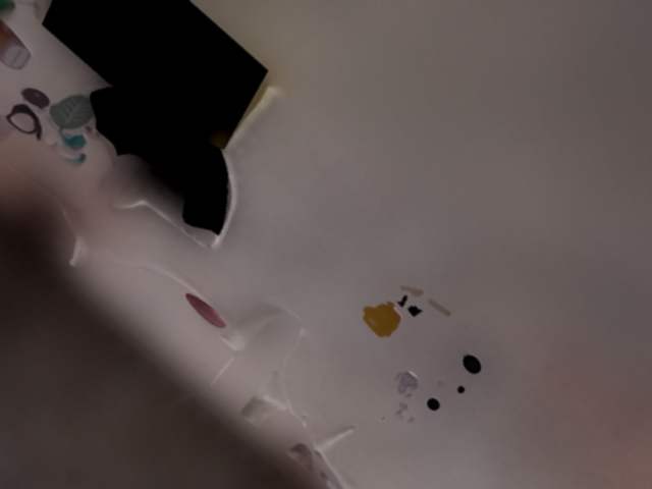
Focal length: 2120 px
Pixel [205, 310] lies at roughly three hundred eighty-nine centimetres from the camera.
Along the camera's viewing axis, pixel [203, 312] is three hundred ninety centimetres out.
Measured from the camera, pixel [202, 301] is three hundred ninety centimetres away.
Seen from the camera, pixel [219, 327] lies at a depth of three hundred ninety centimetres.
